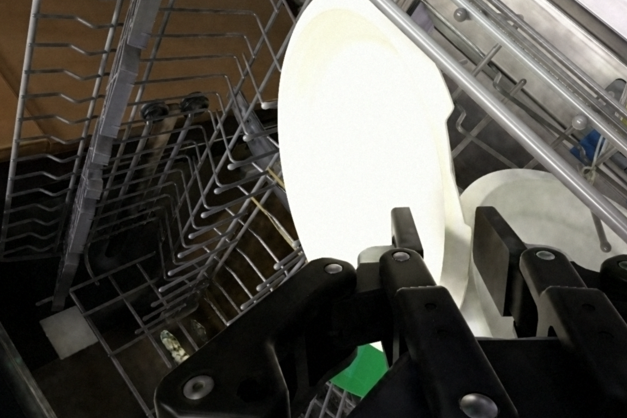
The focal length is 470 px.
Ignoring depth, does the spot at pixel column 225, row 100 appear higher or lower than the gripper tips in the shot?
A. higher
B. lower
A
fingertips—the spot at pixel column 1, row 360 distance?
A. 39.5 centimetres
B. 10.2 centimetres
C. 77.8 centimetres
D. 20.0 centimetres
A
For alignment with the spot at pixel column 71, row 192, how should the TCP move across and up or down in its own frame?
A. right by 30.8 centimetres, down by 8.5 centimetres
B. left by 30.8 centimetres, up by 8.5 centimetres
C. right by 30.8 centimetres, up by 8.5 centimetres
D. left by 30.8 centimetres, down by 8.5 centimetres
D
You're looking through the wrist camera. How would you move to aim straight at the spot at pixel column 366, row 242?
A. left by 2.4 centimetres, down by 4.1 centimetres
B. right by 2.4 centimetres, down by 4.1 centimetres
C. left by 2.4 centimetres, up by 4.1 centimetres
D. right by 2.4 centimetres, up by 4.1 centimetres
A
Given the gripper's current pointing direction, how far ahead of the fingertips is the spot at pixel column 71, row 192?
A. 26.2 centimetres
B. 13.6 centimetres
A
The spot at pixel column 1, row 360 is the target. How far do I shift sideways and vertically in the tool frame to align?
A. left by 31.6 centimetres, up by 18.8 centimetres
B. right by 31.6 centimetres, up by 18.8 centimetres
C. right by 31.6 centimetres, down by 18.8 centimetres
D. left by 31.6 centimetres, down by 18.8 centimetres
D
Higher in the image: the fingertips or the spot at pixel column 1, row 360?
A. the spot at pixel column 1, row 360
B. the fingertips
B
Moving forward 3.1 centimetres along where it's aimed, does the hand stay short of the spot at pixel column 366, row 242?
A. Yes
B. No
A
